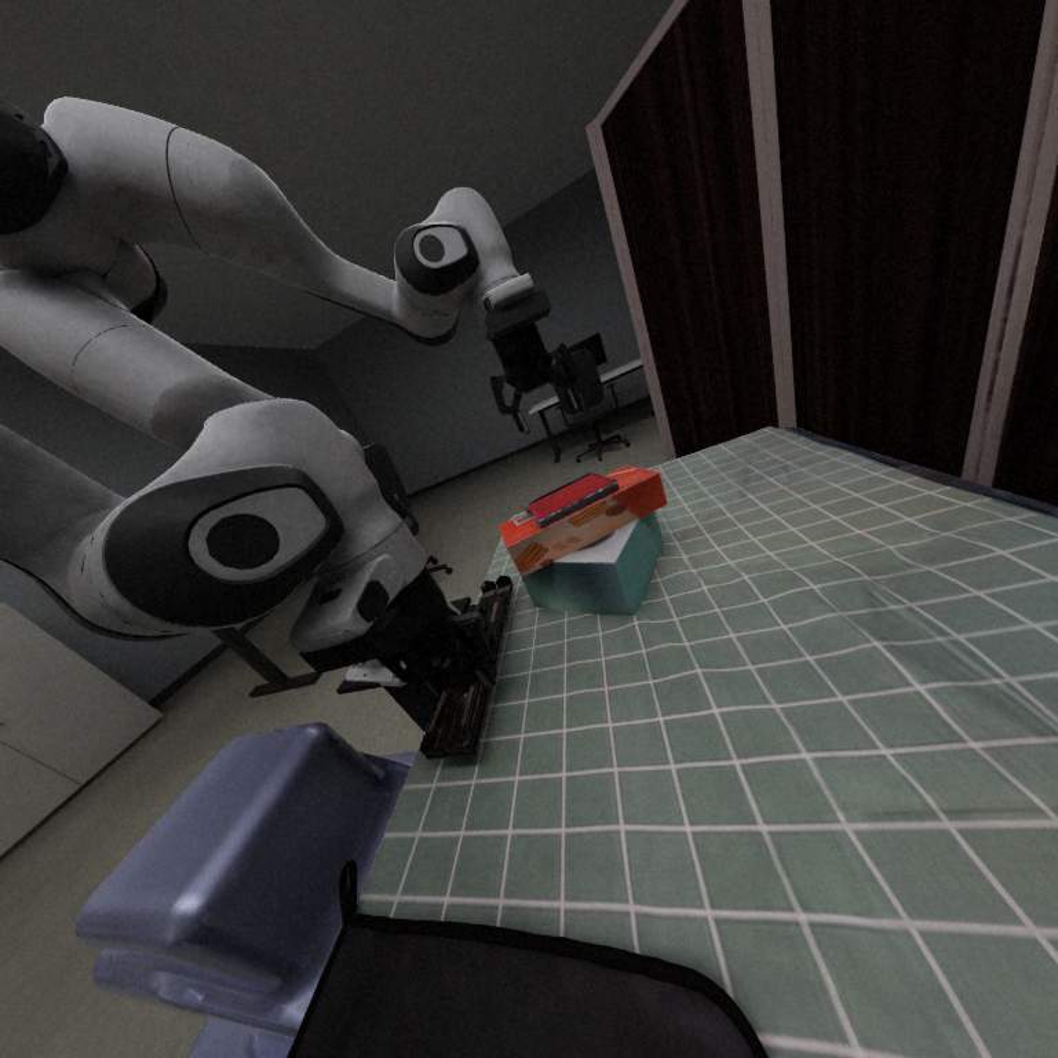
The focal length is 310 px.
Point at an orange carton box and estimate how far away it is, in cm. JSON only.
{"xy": [638, 496], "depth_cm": 42.0}
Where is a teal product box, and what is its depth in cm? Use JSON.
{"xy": [620, 582], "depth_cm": 37.9}
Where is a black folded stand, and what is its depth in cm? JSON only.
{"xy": [459, 719], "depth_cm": 32.6}
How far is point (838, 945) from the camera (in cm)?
16.1
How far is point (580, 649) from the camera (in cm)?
39.7
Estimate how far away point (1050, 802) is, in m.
0.17
